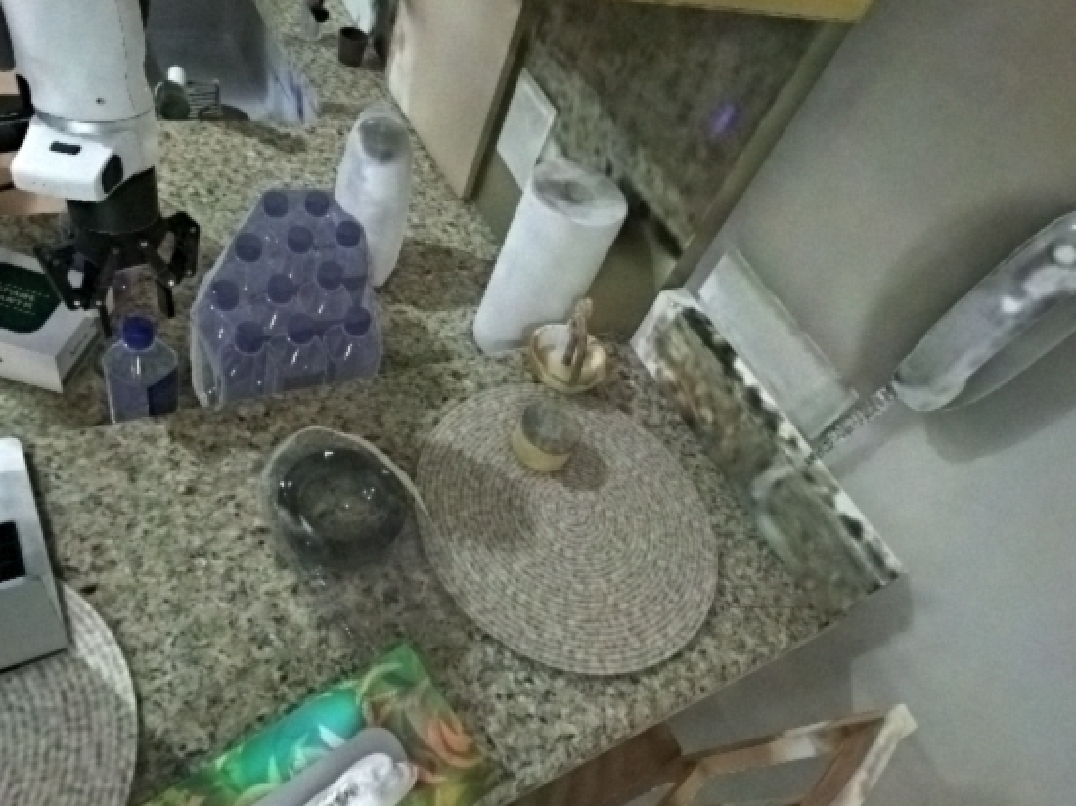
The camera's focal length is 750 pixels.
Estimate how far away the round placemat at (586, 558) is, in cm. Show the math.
Real size ~ 36.8 cm
Endpoints: (513, 385), (634, 672)
Apparent size = sqrt((634 - 513)**2 + (672 - 385)**2) = 311 px
Distance from the camera = focal length * real size / apparent size = 750 * 36.8 / 311 = 88.7 cm
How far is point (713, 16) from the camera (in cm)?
84.8
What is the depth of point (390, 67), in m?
1.491
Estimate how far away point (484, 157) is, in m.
1.311
